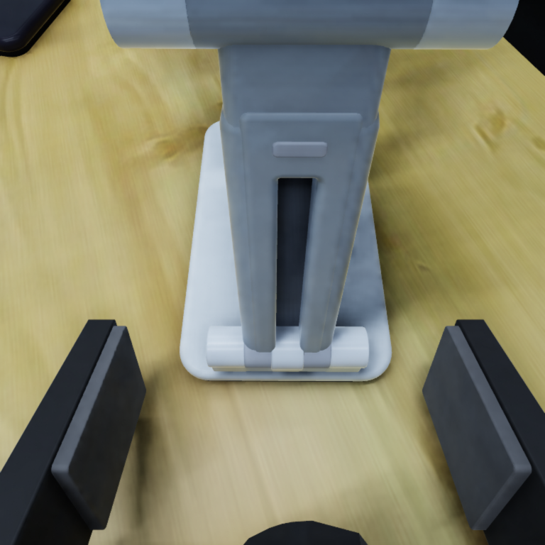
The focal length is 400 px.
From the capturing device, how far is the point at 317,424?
121 millimetres

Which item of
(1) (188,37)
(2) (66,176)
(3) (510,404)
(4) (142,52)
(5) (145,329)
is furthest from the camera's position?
(4) (142,52)

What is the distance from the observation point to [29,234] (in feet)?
0.51

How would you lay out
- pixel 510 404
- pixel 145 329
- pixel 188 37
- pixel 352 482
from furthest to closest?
pixel 145 329
pixel 352 482
pixel 510 404
pixel 188 37

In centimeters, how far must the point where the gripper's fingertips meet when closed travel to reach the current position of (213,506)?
4.6

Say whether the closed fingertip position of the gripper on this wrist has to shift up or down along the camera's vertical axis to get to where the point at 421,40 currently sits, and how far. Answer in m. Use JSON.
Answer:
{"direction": "up", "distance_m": 0.051}

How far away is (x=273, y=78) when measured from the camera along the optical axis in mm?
53

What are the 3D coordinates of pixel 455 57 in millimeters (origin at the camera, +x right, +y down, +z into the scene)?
(94, -110, 206)

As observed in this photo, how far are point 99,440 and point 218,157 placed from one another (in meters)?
0.11

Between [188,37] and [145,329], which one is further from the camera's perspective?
[145,329]

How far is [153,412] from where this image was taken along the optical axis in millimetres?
123

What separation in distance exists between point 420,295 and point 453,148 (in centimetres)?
7.6

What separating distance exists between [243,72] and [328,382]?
9.9 cm

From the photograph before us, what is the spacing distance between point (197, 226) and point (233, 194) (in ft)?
0.26

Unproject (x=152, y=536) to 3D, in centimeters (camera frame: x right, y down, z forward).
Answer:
(-3.2, 7.1, 10.8)

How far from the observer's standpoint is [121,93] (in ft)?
0.63

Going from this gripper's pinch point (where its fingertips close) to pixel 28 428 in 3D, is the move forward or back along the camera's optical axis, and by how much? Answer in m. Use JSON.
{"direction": "back", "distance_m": 0.032}

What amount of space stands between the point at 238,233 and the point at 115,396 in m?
0.05

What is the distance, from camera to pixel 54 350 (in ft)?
0.43

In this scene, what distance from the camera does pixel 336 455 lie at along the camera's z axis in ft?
0.39

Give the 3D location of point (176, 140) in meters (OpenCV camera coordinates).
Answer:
(-0.043, -0.058, 0.178)

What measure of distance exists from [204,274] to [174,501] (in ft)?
0.22

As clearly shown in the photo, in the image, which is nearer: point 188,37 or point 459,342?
point 188,37

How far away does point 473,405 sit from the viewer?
8.5cm

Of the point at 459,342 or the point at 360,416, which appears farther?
the point at 360,416

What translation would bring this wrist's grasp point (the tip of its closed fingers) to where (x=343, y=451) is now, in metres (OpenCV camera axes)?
(0.018, 0.029, 0.010)

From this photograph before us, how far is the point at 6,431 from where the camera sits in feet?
0.40
